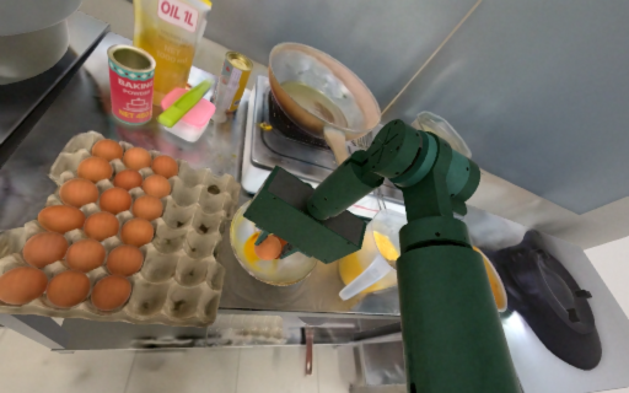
Operator: how far away is the egg tray located at column 184, row 280 from the camera in this shot
Robot: Depth: 18.3 inches.
Operator: Please report the distance between the lens and the wok located at column 306, row 81.
Robot: It's about 29.4 inches away.
Operator: Estimate how far from the lens the red open tin can located at column 130, row 89 is.
Robot: 19.8 inches.
Operator: Is the distance from the camera to the point at column 312, row 338 greater than the distance to the point at column 32, row 69?
Robot: yes
Operator: How much is the distance from the egg tray located at column 184, row 280 to the wok located at column 306, row 81?
Robot: About 23.1 inches, straight-line.
Operator: Camera-to-light brown egg located at column 265, row 248 range?
Robot: Somewhere near 18.2 inches.
Operator: How much distance separates the camera from the point at column 361, row 118?
Robot: Somewhere near 28.9 inches.
